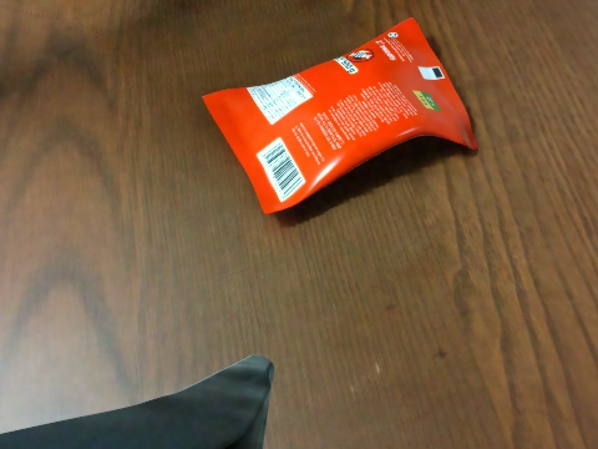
Is pixel 55,228 nearer to the camera than pixel 394,404, or the other way round?
pixel 394,404

I want to know how far the red snack packet at 406,101 is from the camera. I need it in inches. A rough figure will do. Number only.
18

how far away is pixel 122,238 from the camera in this shot
I need it in inches. A rough figure will do. Number only.
18

Tell me the distance from the viewpoint to pixel 71,311. I need it in inches. A rough figure will do. Number only.
17

